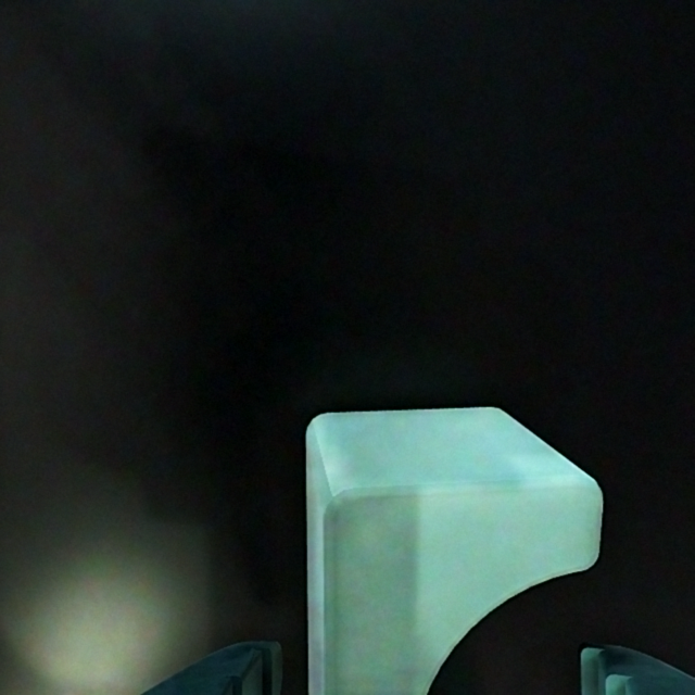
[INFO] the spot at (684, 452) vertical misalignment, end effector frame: up 0.026 m
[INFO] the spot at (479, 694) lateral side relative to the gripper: right
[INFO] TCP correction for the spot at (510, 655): right 0.021 m, then down 0.005 m
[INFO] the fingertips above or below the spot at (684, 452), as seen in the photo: below
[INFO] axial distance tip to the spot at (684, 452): 0.008 m
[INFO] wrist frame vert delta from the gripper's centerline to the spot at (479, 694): down 0.012 m
